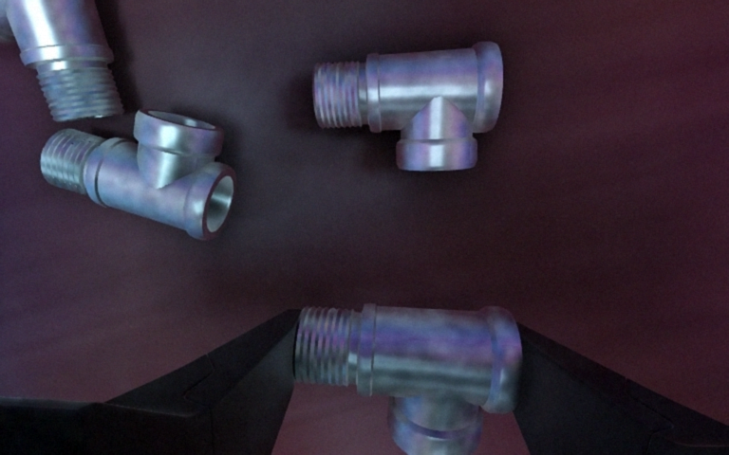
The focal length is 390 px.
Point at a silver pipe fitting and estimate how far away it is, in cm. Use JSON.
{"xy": [460, 358], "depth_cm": 8.9}
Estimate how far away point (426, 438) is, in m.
0.093
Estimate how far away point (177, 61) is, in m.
0.128
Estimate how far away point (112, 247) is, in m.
0.146
